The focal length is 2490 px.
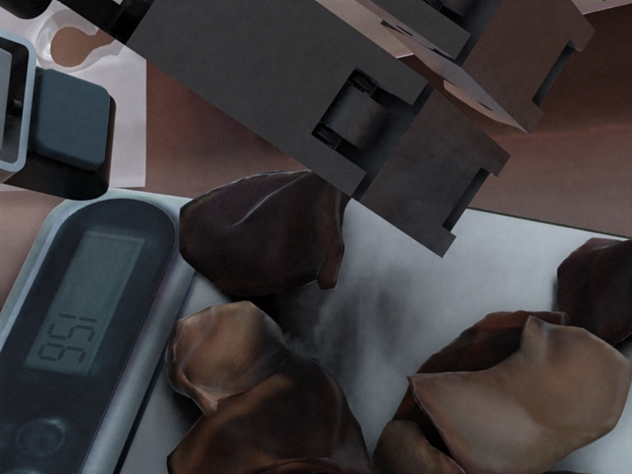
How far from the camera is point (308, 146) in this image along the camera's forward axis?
1.524 ft

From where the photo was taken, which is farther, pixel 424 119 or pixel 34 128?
pixel 34 128

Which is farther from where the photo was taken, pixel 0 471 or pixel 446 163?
pixel 0 471

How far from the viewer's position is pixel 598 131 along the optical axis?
646 mm

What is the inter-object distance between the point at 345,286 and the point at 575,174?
0.316ft

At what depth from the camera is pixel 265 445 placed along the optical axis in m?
0.519

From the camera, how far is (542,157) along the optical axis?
639mm

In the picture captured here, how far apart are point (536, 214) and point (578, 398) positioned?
11.0cm

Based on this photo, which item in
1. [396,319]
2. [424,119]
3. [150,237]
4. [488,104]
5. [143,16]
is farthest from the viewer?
[150,237]

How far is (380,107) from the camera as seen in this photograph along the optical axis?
0.475m

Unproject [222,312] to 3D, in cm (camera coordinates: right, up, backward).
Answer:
(-2.1, -1.7, -55.1)

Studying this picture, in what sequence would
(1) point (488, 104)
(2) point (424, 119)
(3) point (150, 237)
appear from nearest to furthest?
(2) point (424, 119) → (1) point (488, 104) → (3) point (150, 237)

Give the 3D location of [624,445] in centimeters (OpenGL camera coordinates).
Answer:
(6.6, -4.4, -53.2)

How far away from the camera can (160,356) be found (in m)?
0.548

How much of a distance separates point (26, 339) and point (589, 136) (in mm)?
162

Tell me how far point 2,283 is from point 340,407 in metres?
0.118

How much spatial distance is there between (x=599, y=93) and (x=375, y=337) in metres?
0.135

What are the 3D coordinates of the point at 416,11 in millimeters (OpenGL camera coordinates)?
(19, 42, -466)

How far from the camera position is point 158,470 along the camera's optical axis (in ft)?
1.721

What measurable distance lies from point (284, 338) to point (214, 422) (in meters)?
0.034

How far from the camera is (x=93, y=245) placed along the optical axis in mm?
597

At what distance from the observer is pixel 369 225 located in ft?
1.895

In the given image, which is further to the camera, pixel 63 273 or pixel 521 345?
pixel 63 273
